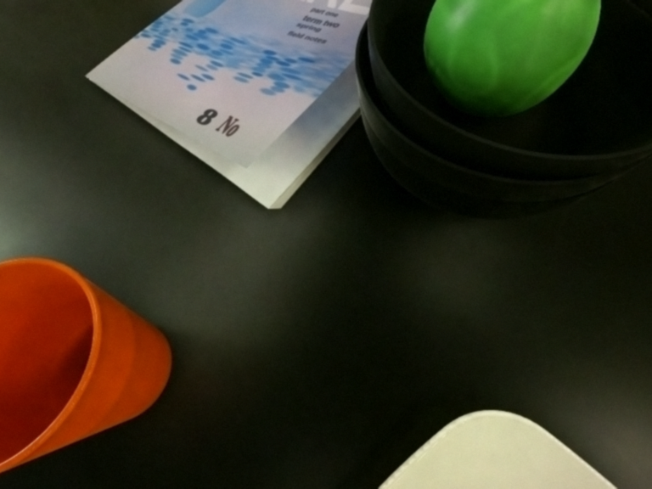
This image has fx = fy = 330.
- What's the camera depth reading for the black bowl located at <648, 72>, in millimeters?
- About 178 millimetres
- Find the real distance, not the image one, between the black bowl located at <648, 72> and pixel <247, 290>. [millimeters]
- About 262 millimetres
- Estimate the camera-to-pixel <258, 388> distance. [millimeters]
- About 188 millimetres
